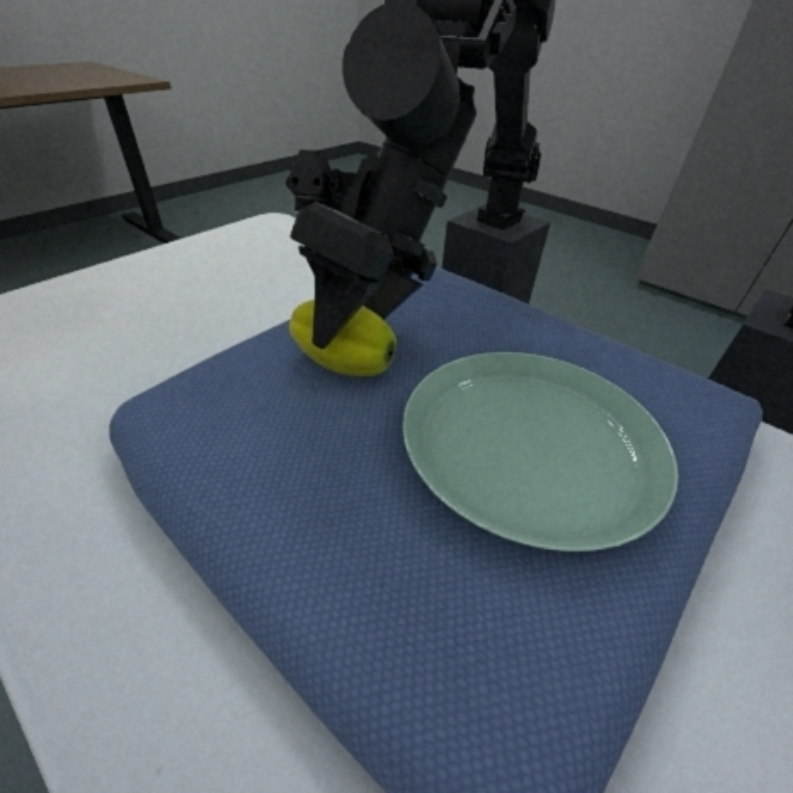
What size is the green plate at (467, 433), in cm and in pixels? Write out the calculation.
True span ~ 19.8 cm
Edges: (405, 406), (675, 496)
Apparent span = sqrt((675 - 405)**2 + (496 - 406)**2) = 285 px
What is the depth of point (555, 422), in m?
0.376
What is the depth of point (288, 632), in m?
0.260
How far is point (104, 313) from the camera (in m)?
0.575
